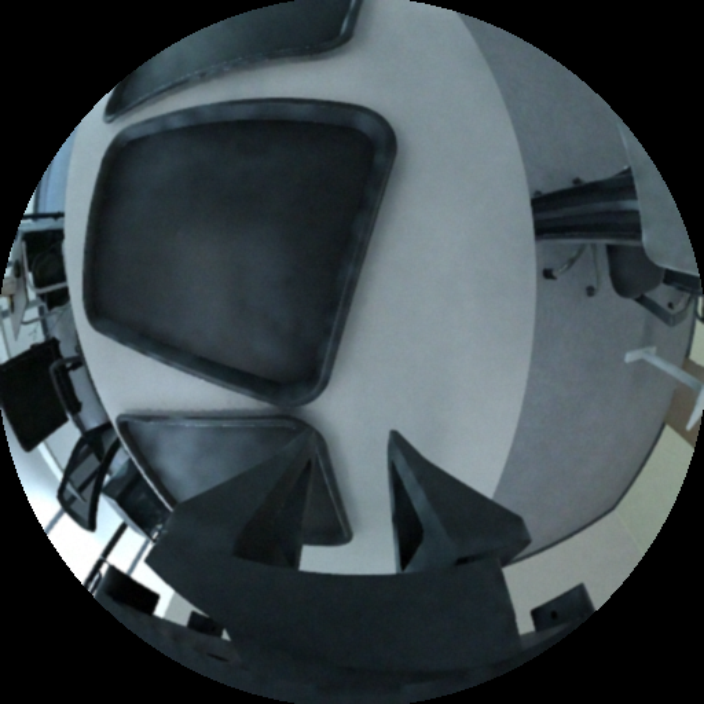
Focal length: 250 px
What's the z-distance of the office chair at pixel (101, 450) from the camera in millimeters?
Roughly 544 mm

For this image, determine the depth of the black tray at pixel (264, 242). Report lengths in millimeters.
Roughly 203 mm

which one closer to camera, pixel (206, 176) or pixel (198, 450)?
Pixel (206, 176)

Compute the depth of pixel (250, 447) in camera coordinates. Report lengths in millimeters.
Roughly 289 mm

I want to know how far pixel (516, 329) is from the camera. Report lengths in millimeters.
Roughly 223 mm

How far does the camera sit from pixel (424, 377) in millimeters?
Roughly 247 mm

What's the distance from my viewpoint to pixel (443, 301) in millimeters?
Roughly 219 mm

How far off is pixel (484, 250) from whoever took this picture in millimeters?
Roughly 199 mm

